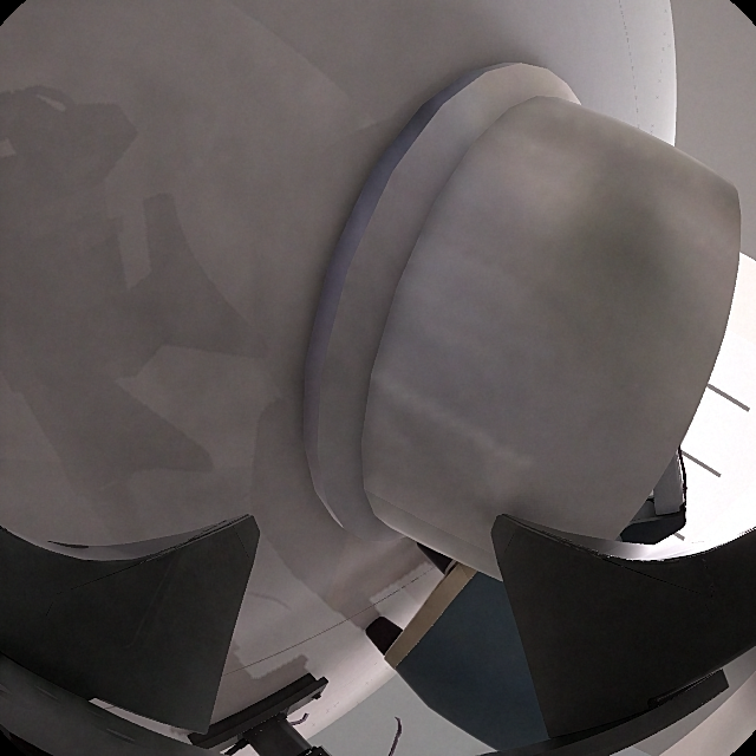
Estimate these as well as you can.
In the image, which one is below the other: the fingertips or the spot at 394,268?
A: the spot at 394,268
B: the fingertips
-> B
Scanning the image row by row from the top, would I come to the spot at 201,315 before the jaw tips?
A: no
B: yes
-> B
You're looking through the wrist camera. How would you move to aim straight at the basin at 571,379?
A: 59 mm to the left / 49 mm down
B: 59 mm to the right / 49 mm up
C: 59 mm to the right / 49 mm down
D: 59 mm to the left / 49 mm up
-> B
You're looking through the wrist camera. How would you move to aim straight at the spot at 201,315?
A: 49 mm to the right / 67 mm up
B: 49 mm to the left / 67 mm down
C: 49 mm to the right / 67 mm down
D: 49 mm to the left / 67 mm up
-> D
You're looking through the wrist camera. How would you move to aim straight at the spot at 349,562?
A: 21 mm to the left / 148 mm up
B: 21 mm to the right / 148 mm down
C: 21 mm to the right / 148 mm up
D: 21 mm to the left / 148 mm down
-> D
